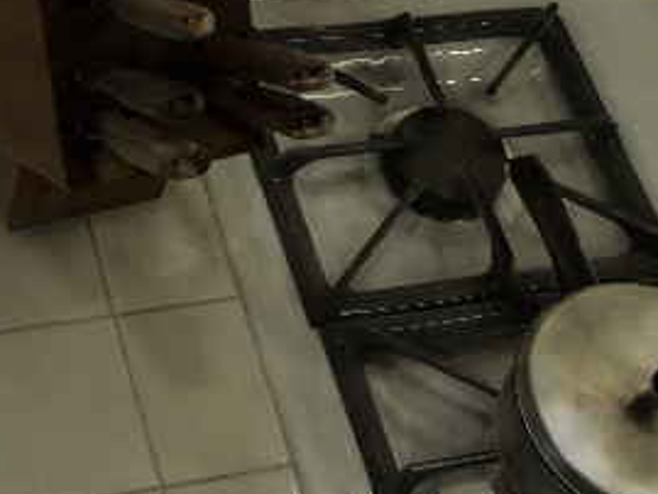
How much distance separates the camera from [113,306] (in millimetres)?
1013

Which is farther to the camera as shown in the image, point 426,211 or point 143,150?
point 426,211

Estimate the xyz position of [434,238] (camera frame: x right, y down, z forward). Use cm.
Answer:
(6.9, -0.6, 113.8)

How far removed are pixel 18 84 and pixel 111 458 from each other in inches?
8.58

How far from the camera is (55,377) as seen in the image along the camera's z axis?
978 mm

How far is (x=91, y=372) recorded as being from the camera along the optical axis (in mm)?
986

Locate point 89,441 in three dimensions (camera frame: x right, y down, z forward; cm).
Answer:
(-13.5, 11.0, 96.4)

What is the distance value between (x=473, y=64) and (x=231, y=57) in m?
0.422

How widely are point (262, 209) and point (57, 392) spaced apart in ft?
0.651

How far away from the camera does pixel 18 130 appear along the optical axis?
925 mm

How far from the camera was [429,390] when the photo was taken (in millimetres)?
1073

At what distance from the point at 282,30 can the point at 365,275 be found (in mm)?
186

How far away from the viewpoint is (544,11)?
47.96 inches

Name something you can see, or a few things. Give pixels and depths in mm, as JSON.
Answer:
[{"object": "knife", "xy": [152, 8], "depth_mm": 783}]

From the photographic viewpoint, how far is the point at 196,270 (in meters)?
1.042

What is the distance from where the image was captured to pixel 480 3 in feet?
4.084
